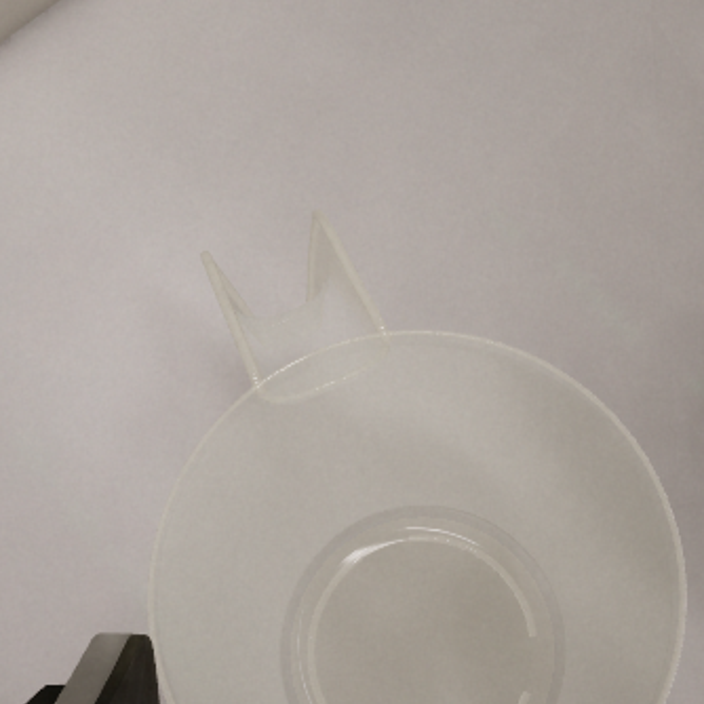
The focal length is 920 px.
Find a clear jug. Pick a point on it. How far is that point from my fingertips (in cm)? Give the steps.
Where the fingertips would meet: at (468, 619), depth ~ 13.7 cm
Clear jug: at (475, 496), depth ~ 21.4 cm
Ahead = object depth - fingertip depth = 21.4 - 13.7 = 7.7 cm
Right of the fingertips ~ 0.5 cm
Down from the fingertips ~ -0.9 cm
Total distance = sqrt(ahead**2 + right**2 + down**2) = sqrt(7.7**2 + 0.5**2 + (-0.9)**2) = 7.8 cm
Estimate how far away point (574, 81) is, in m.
0.290
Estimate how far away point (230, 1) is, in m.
0.304
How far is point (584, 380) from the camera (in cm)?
24.8
